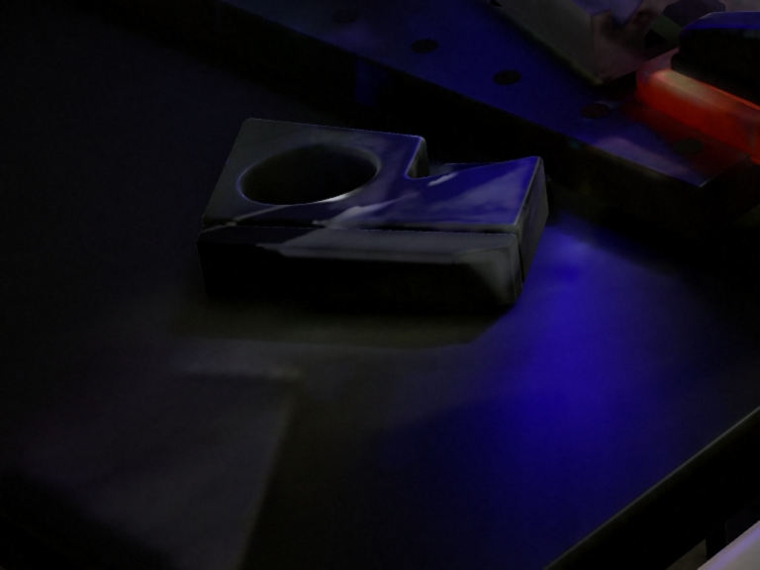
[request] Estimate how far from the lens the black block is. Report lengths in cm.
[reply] Close to 52.4 centimetres.
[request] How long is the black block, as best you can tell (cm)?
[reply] About 6.7 centimetres, I think.
